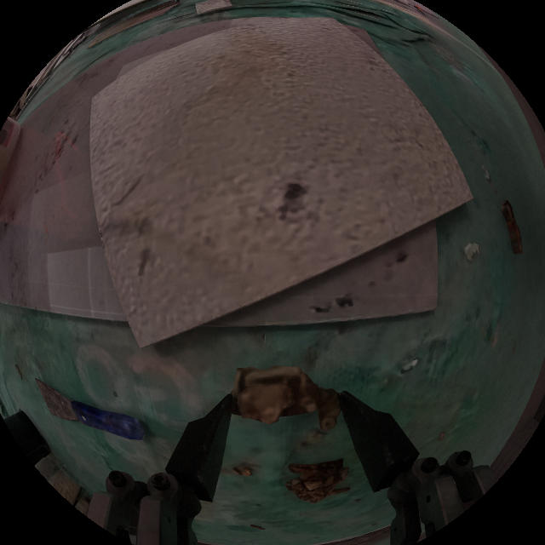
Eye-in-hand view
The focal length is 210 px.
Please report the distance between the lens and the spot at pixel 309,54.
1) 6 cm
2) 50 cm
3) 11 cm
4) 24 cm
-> 3)
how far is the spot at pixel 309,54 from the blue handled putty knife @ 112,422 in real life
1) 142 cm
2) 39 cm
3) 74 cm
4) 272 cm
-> 2)
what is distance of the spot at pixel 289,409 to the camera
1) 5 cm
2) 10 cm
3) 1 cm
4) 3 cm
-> 2)
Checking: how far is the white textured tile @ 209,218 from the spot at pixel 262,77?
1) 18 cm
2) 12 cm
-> 2)
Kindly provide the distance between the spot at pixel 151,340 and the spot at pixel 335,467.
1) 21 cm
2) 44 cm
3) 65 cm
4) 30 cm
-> 1)
